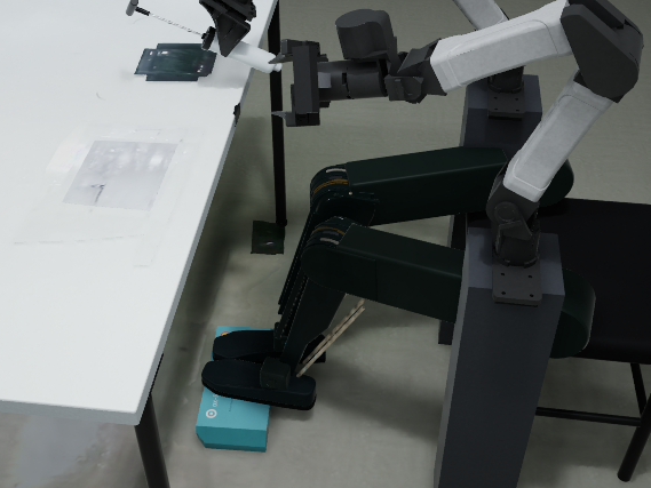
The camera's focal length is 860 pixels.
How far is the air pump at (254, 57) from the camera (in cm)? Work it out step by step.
Actual span ≈ 9.6 cm
Opposite edges: (233, 48), (281, 68)
Apparent span = √((281 - 233)² + (68 - 48)²) = 52 px
Depth = focal length × actual span / apparent span = 860 × 9.6 / 52 = 158.8 cm
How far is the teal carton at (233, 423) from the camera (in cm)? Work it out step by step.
Actual span ≈ 16.1 cm
Opposite edges: (198, 416), (268, 430)
Apparent span = √((268 - 198)² + (430 - 416)²) = 71 px
Depth = focal length × actual span / apparent span = 860 × 16.1 / 71 = 195.0 cm
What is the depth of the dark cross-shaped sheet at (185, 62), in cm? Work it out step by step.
Actual span ≈ 14.9 cm
Opposite edges: (139, 61), (213, 63)
Apparent span = √((213 - 139)² + (63 - 61)²) = 74 px
Depth = focal length × actual span / apparent span = 860 × 14.9 / 74 = 173.2 cm
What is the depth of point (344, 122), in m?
2.863
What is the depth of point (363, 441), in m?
1.894
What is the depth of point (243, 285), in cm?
228.4
